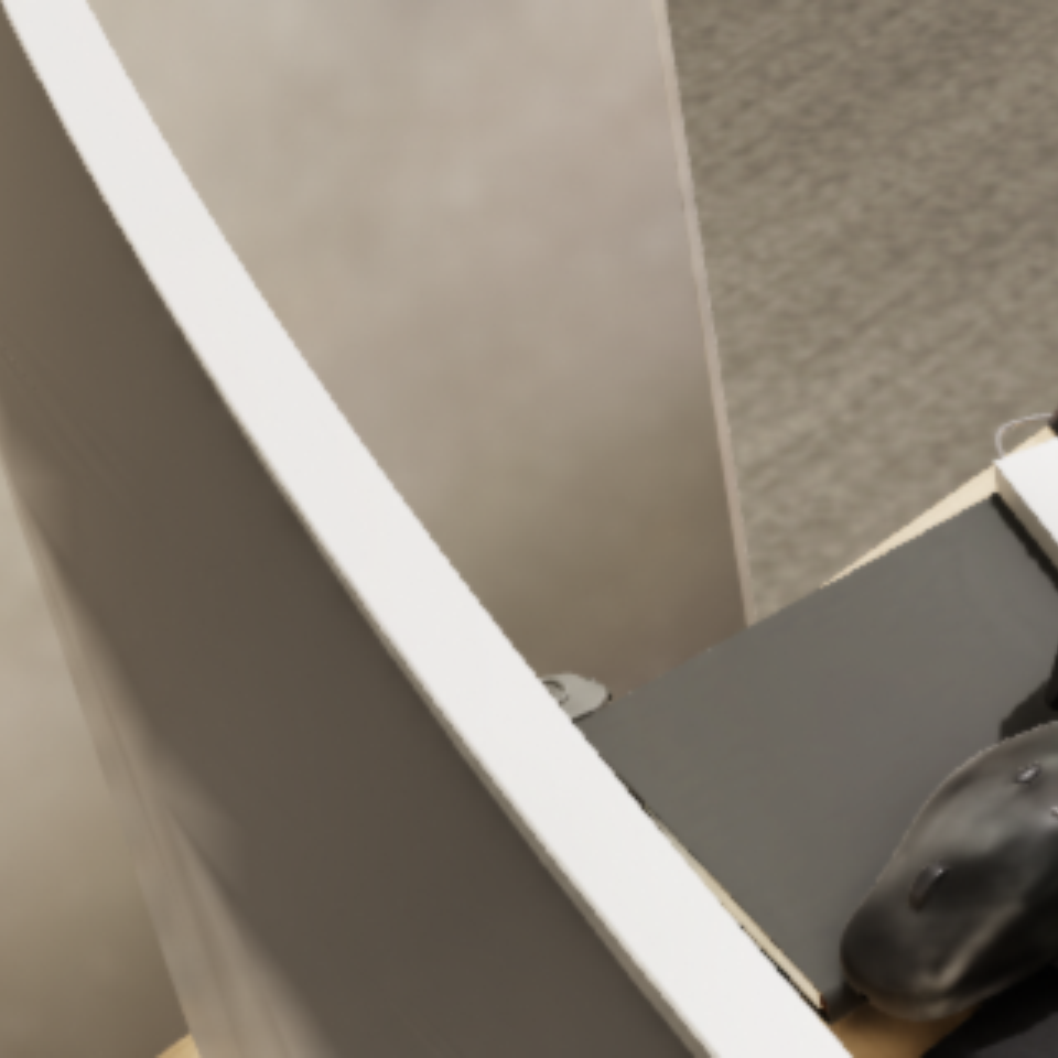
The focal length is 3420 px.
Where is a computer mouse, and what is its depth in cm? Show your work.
Pixel: (1033, 871)
Opposite edges: (983, 750), (1042, 968)
Apparent span = sqrt((1042 - 983)^2 + (968 - 750)^2) = 226 px
Actual span ≈ 7.0 cm
Distance from the camera = focal length * actual span / apparent span = 3420 * 7.0 / 226 = 105.9 cm
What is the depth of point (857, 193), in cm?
259.2
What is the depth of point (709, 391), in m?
1.317
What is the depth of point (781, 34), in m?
2.753
